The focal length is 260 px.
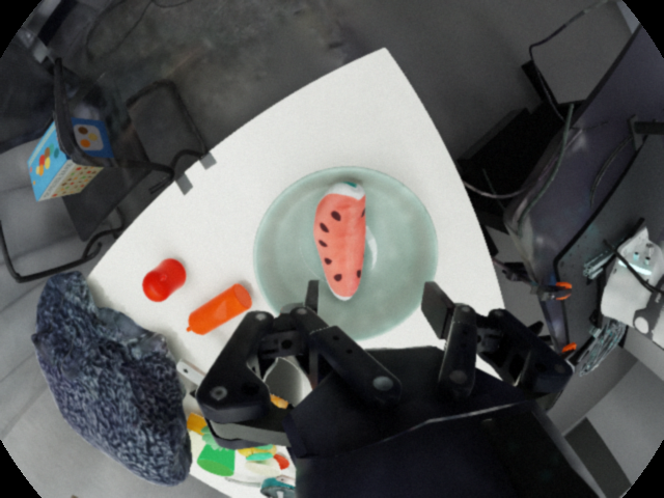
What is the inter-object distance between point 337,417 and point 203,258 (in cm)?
30.1

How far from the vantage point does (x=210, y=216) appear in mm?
297

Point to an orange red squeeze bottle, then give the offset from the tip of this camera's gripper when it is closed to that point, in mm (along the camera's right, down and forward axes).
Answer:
(230,304), offset (-147, 40, 124)

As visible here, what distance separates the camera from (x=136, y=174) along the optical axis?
2.061ft

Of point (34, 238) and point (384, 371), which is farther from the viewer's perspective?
point (34, 238)

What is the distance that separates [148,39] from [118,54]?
0.687 ft

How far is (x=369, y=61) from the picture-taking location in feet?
0.82

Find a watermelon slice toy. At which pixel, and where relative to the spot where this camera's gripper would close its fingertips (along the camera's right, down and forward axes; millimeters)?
(335,250), offset (-23, -25, 84)

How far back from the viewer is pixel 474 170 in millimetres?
848

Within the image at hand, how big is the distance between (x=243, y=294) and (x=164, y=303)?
14.1 cm

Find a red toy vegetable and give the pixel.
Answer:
(160, 285)

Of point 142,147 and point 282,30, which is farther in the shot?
point 282,30

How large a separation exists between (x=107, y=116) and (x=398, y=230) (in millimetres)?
950

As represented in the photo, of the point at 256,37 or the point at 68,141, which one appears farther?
the point at 256,37

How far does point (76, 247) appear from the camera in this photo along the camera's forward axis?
76.8cm

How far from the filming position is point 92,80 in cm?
79.6

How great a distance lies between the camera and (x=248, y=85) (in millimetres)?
905

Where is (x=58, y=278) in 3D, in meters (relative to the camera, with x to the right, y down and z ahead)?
(-0.480, 0.052, 0.281)

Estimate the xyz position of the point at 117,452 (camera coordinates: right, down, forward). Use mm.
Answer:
(-314, 298, 209)

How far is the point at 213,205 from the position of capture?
0.29m
